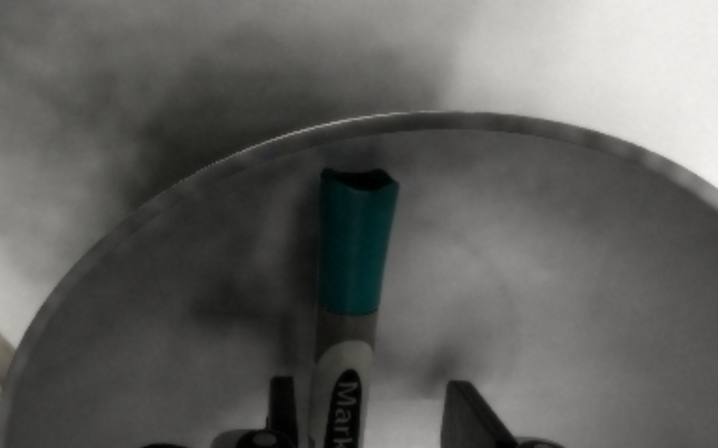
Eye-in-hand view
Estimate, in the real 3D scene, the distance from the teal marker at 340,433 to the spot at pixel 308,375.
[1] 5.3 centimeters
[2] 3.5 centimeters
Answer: [2]
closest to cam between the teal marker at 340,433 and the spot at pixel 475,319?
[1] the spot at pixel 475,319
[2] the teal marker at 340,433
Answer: [2]
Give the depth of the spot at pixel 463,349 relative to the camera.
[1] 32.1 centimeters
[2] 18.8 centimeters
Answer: [2]
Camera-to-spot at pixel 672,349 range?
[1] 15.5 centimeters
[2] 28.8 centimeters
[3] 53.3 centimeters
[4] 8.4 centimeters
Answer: [1]
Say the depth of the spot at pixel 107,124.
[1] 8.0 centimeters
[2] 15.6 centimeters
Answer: [2]
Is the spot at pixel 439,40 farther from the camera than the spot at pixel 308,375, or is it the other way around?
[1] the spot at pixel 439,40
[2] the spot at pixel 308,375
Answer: [2]
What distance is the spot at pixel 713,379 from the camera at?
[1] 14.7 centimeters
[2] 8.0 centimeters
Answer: [1]
